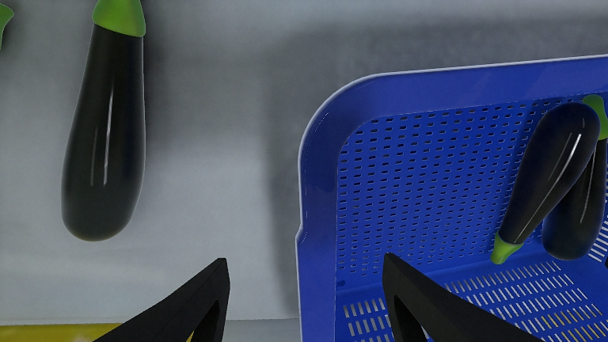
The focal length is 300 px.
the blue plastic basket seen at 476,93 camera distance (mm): 130
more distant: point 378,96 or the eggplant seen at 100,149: eggplant seen at 100,149
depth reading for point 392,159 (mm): 259
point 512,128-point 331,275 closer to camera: point 331,275
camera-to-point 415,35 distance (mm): 224
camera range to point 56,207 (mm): 223
